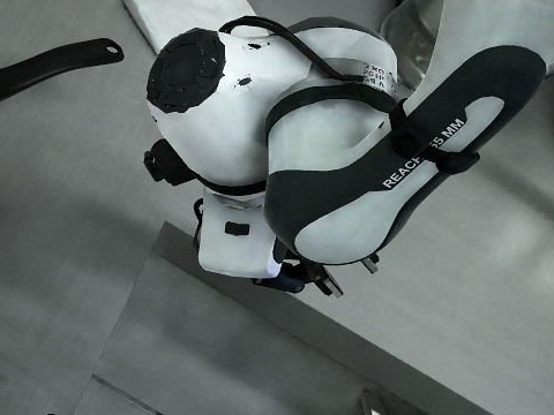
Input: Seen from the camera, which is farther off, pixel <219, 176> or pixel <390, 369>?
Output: pixel <390, 369>
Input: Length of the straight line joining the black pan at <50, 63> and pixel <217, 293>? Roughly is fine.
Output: 0.3 m
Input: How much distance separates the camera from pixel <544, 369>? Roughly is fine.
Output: 2.2 m
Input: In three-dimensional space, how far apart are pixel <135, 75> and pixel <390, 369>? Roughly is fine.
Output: 0.4 m
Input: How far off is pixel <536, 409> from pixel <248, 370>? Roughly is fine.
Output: 0.3 m
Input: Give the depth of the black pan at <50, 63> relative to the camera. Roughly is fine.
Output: 2.0 m
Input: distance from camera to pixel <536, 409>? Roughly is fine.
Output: 2.1 m
